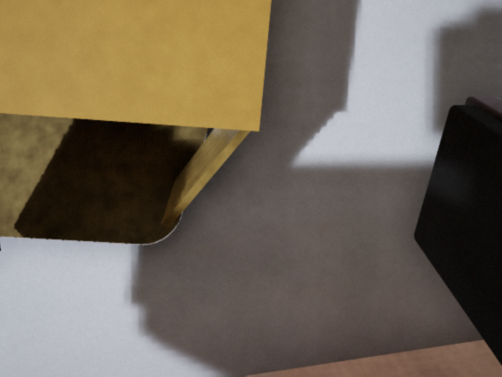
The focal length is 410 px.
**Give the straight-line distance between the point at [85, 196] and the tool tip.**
around 31 millimeters

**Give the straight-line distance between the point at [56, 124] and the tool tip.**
around 41 millimeters

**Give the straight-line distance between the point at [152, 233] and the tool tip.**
around 23 millimeters

